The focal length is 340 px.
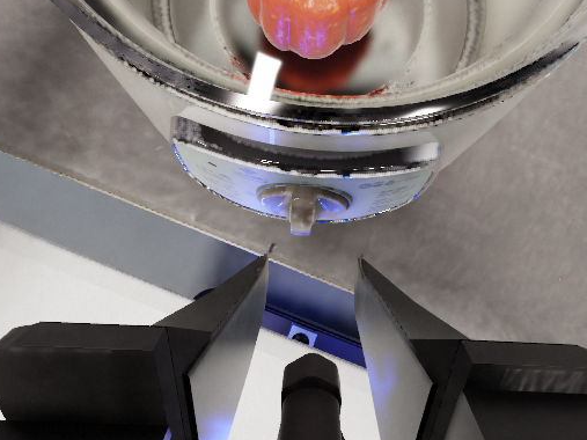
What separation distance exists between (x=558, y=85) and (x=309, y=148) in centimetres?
24.9

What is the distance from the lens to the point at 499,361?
0.052 metres

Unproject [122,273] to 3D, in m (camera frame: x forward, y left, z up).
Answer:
(0.238, 0.114, -0.036)

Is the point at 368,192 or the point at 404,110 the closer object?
the point at 404,110

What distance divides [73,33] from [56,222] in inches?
36.02

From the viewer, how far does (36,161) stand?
0.249 m

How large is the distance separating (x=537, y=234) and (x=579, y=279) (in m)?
0.043

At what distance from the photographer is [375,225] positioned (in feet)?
0.782

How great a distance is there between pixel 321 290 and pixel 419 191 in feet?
2.744

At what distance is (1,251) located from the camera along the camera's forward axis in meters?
0.239

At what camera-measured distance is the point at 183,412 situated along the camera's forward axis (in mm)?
68

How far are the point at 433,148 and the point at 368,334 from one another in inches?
2.84

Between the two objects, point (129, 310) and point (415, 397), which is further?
point (129, 310)

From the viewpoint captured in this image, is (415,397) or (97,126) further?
(97,126)

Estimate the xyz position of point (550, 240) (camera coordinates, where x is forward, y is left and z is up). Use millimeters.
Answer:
(234, -186, -14)

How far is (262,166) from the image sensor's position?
12.3 cm

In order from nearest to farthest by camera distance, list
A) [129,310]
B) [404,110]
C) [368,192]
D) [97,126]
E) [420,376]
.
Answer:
1. [420,376]
2. [404,110]
3. [368,192]
4. [129,310]
5. [97,126]

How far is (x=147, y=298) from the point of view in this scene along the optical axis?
0.233 metres

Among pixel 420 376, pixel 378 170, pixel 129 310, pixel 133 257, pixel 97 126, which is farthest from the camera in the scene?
pixel 133 257

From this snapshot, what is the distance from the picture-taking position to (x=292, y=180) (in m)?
0.132

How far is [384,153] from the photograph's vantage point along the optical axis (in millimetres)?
122

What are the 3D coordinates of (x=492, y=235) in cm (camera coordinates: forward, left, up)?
(23.6, -14.3, -1.1)
